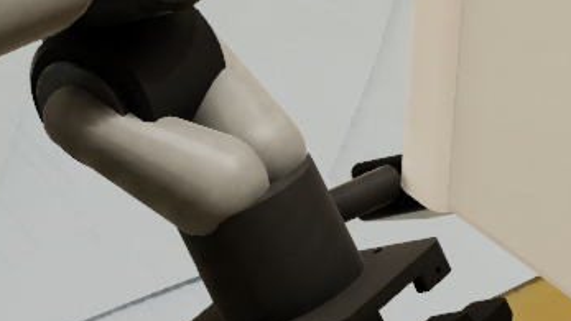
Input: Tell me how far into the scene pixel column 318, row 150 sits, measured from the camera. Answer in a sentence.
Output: The depth at pixel column 318, row 150 is 1.86 m.
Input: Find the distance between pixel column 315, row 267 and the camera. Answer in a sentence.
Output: The camera is separated from pixel column 315, row 267 by 1.45 m.
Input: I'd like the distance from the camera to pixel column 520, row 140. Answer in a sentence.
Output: The camera is separated from pixel column 520, row 140 by 1.34 m.
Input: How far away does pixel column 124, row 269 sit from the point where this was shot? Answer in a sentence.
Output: Pixel column 124, row 269 lies at roughly 1.79 m from the camera.
